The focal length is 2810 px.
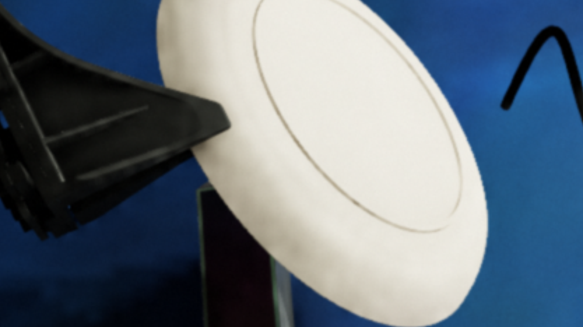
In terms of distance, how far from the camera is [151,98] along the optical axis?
1.199 metres

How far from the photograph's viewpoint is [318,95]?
124.6 centimetres

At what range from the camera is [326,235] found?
119.9 cm

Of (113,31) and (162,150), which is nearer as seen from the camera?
(162,150)

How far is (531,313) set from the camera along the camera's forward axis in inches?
55.74

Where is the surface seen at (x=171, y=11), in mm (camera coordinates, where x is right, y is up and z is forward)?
(-53, 67, 1236)

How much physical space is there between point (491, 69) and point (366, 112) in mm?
248

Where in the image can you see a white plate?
[365, 227]

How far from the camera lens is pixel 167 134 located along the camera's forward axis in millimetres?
1193

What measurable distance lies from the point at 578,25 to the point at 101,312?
0.982ft

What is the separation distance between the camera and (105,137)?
3.919ft

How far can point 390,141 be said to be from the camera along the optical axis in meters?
1.269

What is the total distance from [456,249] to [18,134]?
0.210m

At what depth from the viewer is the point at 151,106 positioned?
119.7 centimetres

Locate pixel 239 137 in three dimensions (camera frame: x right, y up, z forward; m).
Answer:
(-0.022, 0.011, 1.195)

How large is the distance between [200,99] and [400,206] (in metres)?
0.108
